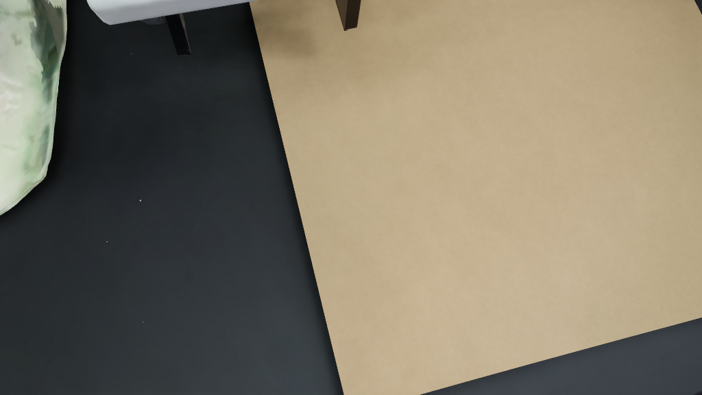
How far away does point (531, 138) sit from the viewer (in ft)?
1.20

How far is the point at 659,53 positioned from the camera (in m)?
0.39

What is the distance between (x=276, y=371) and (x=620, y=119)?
0.846 ft

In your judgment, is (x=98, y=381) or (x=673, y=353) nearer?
(x=98, y=381)

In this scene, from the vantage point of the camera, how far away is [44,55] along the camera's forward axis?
1.090ft

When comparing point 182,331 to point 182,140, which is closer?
point 182,331

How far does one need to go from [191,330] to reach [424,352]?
4.85 inches

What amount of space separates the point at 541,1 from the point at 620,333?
0.720 feet

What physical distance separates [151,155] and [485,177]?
0.20m

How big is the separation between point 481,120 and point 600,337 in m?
0.14

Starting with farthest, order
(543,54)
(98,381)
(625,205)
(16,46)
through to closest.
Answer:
(543,54) → (625,205) → (16,46) → (98,381)

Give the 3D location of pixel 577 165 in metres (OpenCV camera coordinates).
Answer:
(0.138, -0.019, 0.363)

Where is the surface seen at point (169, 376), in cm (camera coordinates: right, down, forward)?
(-9.2, 9.1, 30.5)

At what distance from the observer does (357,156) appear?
350mm

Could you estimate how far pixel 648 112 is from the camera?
37.8 cm

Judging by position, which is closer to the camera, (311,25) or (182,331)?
(182,331)

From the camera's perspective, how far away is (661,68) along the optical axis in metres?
0.39

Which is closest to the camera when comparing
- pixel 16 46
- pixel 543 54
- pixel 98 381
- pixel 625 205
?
pixel 98 381

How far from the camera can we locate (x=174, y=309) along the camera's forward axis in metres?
0.32

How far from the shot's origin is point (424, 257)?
13.12 inches

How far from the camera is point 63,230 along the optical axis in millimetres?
324

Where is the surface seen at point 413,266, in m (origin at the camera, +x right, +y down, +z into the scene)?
(0.035, 0.038, 0.331)

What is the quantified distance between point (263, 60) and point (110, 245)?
0.14 metres
